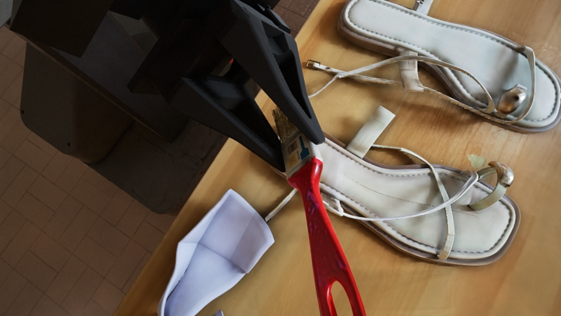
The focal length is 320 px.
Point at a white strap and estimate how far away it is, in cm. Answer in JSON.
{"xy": [444, 255], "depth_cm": 29.3}
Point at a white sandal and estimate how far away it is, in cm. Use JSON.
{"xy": [480, 54], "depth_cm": 35.0}
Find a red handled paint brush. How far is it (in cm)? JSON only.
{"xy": [324, 260], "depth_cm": 13.0}
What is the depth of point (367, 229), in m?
0.324
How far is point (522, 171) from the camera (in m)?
0.326
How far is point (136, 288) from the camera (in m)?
0.327
